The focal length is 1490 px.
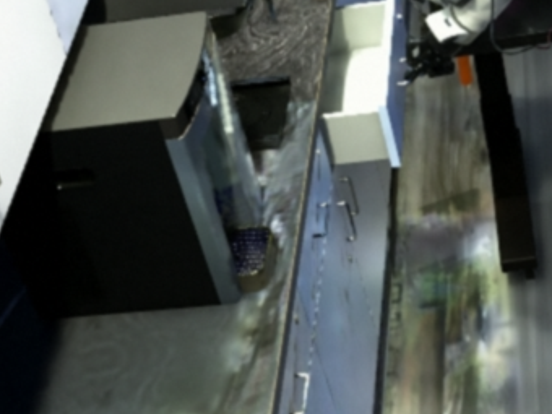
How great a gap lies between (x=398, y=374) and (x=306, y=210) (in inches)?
35.69

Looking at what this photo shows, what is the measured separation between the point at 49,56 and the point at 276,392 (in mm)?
661

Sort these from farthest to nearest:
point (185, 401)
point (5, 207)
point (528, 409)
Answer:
point (528, 409), point (185, 401), point (5, 207)

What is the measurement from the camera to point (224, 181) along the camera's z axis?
266.0 centimetres

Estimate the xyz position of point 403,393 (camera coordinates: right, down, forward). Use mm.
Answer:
(306, 449, 3562)

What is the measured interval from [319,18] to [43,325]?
1029 millimetres

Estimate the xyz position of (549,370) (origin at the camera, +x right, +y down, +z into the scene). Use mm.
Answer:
(652, 391, 3513)

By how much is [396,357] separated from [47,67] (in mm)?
1531

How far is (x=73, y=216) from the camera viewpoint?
2541 mm

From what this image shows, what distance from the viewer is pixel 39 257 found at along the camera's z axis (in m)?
2.612

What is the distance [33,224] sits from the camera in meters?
2.565

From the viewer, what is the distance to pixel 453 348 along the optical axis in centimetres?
364.5

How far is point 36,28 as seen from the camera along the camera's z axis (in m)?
2.390

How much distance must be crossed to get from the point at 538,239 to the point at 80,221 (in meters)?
1.690

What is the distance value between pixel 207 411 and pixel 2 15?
2.333 ft

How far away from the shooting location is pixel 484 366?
11.723ft

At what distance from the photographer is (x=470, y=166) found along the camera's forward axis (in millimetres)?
4199

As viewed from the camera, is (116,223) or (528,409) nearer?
(116,223)

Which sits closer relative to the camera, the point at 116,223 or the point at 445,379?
the point at 116,223

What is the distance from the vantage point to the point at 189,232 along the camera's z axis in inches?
99.73

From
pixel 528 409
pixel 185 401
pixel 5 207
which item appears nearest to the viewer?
pixel 5 207

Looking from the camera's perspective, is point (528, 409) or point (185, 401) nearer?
point (185, 401)

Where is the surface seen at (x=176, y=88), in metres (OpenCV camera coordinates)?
(-0.163, -0.194, 2.445)
